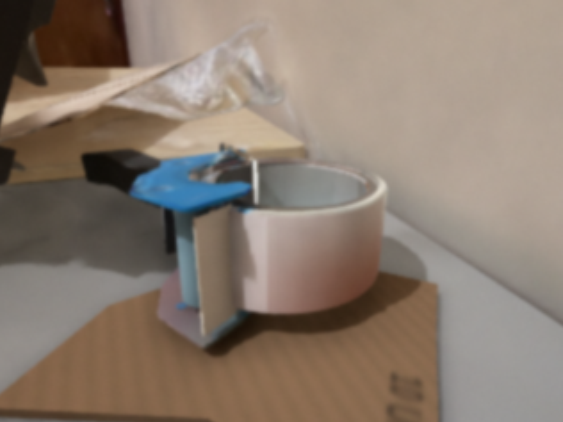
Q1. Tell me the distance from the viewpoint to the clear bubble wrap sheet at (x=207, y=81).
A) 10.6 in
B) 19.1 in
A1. B)

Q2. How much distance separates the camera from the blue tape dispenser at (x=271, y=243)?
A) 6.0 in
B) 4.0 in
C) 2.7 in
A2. A)

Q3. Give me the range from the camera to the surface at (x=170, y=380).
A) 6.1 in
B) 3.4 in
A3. A)

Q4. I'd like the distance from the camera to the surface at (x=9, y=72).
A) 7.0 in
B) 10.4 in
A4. A)

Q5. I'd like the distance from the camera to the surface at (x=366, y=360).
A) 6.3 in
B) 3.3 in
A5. A)

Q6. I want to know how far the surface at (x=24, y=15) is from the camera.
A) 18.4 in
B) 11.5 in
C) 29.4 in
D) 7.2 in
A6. D)

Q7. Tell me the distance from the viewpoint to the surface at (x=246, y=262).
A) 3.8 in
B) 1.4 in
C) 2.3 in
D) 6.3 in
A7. D)

